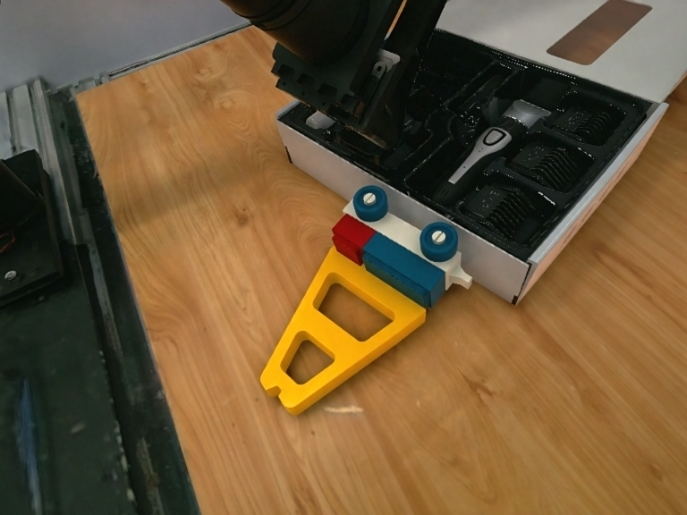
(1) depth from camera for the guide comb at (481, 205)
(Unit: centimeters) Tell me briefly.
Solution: I'd say 35.0 cm.
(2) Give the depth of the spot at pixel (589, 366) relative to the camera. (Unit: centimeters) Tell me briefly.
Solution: Around 31.5 cm.
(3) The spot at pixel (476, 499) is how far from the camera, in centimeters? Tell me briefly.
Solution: About 27.6 cm.
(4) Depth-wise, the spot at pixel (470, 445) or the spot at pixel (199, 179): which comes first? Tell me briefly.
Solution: Should be the spot at pixel (470, 445).
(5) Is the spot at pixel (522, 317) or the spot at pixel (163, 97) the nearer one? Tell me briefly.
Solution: That's the spot at pixel (522, 317).
